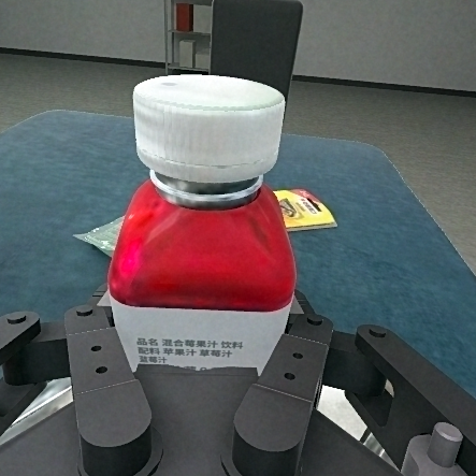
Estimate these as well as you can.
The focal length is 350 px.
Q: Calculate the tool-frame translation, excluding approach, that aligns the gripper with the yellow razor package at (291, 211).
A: Right by 10.5 cm; down by 1.6 cm.
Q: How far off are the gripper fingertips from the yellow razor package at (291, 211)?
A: 31.5 cm.
